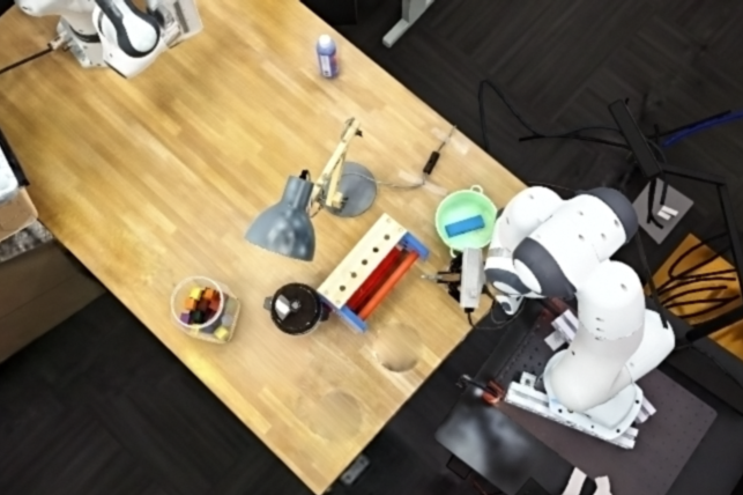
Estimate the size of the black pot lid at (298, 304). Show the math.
Physical size ≈ 12.3 cm
Opposite edges: (277, 326), (314, 289)
Size in pixels = √((314 - 277)² + (326 - 289)²) = 52 px
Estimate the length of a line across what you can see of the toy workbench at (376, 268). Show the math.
Physical size ≈ 25.5 cm
Opposite edges: (338, 314), (407, 232)
Size in pixels = √((407 - 338)² + (314 - 232)²) = 107 px
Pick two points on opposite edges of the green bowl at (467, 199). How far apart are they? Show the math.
Physical size ≈ 15.2 cm
Opposite edges: (439, 234), (494, 206)
Size in pixels = √((494 - 439)² + (234 - 206)²) = 62 px
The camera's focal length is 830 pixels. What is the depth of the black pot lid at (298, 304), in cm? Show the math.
Distance = focal length · physical size / size in pixels = 830 · 12.3 / 52 = 196.3 cm
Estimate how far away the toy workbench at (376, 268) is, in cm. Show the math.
Distance = focal length · physical size / size in pixels = 830 · 25.5 / 107 = 197.8 cm
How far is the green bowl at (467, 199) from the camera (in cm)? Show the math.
Distance = focal length · physical size / size in pixels = 830 · 15.2 / 62 = 203.5 cm
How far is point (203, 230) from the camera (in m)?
2.105
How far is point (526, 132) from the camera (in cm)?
295.2
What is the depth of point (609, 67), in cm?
300.5
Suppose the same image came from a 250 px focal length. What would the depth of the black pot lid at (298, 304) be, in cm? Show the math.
Distance = focal length · physical size / size in pixels = 250 · 12.3 / 52 = 59.1 cm
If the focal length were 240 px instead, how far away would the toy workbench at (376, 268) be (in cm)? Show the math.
Distance = focal length · physical size / size in pixels = 240 · 25.5 / 107 = 57.2 cm
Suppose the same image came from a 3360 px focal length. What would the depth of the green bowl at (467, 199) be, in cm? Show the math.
Distance = focal length · physical size / size in pixels = 3360 · 15.2 / 62 = 823.7 cm
